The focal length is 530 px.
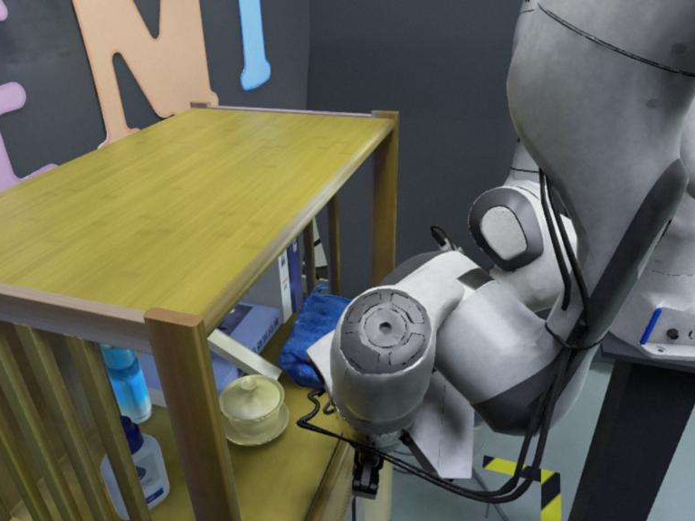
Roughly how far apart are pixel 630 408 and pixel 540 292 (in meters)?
0.487

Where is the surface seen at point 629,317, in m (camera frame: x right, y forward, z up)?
(0.489, 0.931, -0.099)

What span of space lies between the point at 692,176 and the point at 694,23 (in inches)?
21.11

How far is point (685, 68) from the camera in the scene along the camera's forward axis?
295mm

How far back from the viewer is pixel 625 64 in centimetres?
29.4

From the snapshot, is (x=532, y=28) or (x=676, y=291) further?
(x=676, y=291)

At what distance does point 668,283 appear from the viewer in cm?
87.4

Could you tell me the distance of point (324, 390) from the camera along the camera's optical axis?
1.824 feet

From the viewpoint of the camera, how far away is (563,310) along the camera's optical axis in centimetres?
38.2

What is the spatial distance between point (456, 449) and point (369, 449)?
0.294 feet

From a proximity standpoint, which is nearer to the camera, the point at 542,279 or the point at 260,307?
the point at 542,279

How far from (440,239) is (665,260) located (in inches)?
14.59

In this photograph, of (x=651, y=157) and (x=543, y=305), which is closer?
(x=651, y=157)

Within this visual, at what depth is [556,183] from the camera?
1.151 ft

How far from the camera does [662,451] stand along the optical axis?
103.3cm

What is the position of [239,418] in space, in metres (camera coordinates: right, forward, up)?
(-0.150, 0.721, -0.218)

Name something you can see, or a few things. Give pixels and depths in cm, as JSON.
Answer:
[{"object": "cream tea cup", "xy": [257, 423], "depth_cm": 72.7}, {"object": "cream crockery", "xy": [239, 400], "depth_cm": 73.4}]

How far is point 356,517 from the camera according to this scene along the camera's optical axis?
0.899 m
